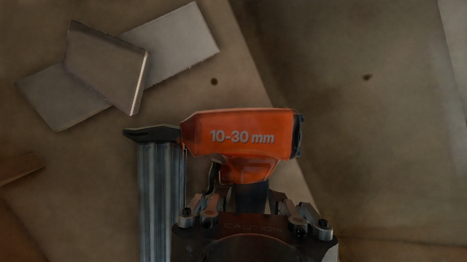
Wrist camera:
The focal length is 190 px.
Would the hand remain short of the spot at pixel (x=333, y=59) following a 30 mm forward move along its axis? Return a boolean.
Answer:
True
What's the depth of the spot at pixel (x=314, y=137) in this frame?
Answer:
It's 336 mm away.
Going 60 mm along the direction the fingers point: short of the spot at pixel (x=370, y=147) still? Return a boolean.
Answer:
True
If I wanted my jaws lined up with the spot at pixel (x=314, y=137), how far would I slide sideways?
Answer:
From here, 115 mm right.
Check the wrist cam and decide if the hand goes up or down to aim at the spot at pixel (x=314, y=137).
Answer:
Up, as the camera sees it.
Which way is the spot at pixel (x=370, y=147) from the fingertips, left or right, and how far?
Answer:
186 mm right or so.
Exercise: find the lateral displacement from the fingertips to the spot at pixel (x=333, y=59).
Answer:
I'd say 121 mm right.
